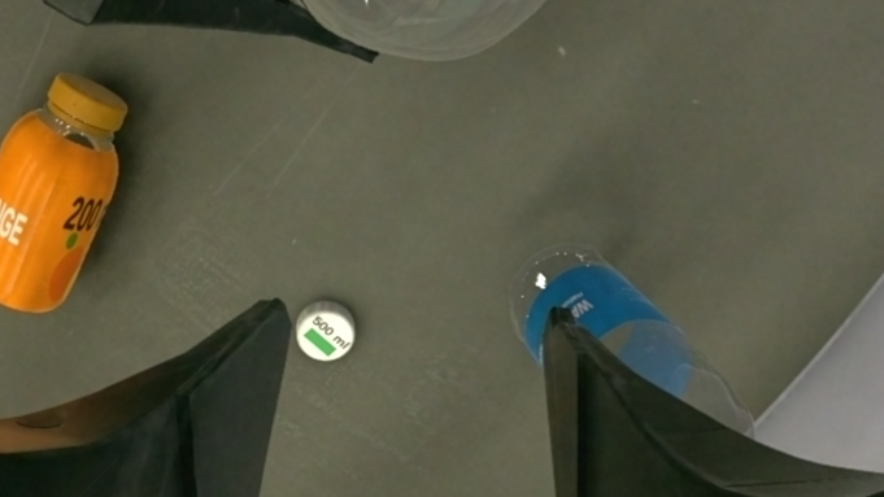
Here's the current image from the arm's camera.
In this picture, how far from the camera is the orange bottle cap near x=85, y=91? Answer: The depth is 29 centimeters.
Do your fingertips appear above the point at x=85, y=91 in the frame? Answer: No.
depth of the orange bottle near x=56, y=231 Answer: It's roughly 29 centimeters from the lens.
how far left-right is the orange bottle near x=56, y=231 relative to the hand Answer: My estimate is 17 centimeters to the left.
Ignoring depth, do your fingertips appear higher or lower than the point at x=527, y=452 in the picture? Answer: The fingertips are higher in the picture.
